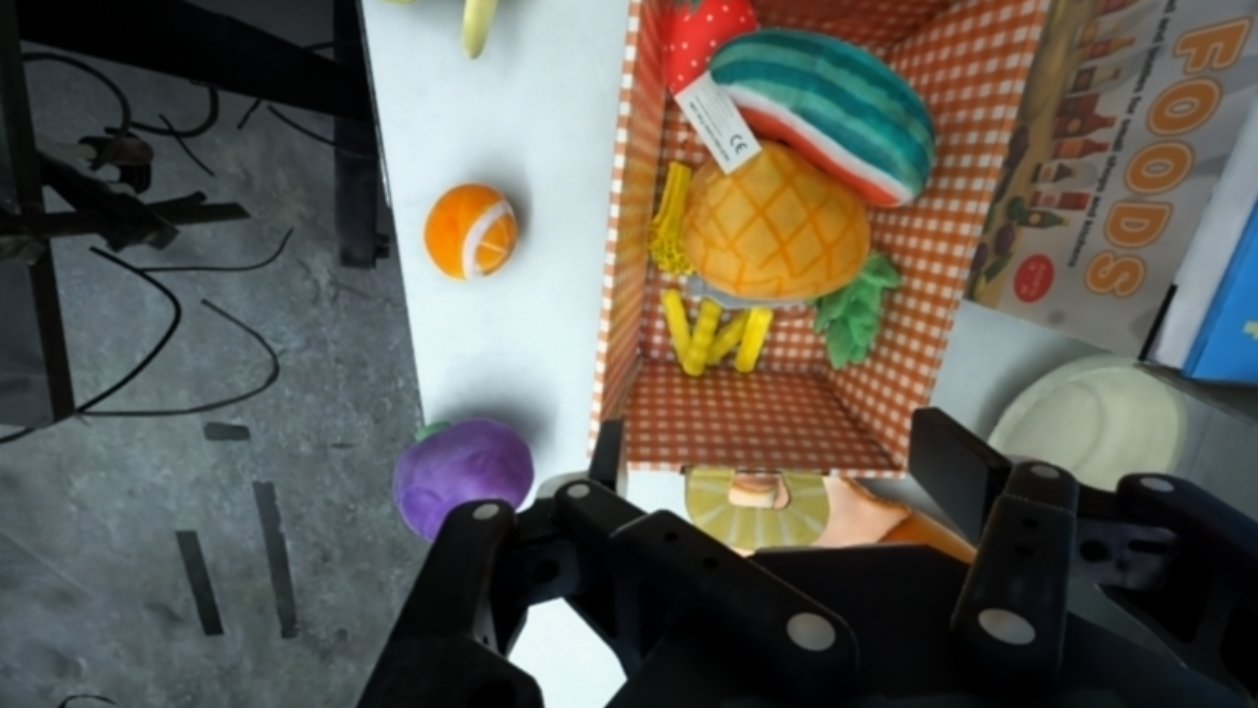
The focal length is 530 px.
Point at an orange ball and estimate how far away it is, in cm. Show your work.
Location: (486, 220)
Edge pixels: (470, 183), (470, 279)
Size in pixels = 279 - 183 = 96 px
True size ≈ 5.2 cm
Distance from the camera = focal length · true size / size in pixels = 530 · 5.2 / 96 = 28.7 cm
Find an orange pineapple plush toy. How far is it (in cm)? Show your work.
Location: (789, 243)
Edge pixels: (719, 288), (817, 169)
Size in pixels = √((817 - 719)² + (288 - 169)²) = 154 px
True size ≈ 7.4 cm
Distance from the camera = focal length · true size / size in pixels = 530 · 7.4 / 154 = 25.5 cm
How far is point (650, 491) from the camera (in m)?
0.404
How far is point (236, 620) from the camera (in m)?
1.438
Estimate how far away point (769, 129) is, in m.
0.256
